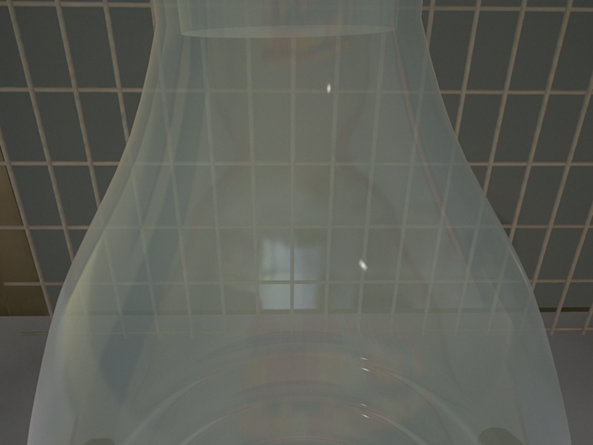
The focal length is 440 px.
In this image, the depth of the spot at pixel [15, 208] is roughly four hundred three millimetres.
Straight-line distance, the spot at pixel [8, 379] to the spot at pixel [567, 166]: five hundred millimetres.
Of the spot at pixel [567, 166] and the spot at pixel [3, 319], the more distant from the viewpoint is the spot at pixel [3, 319].
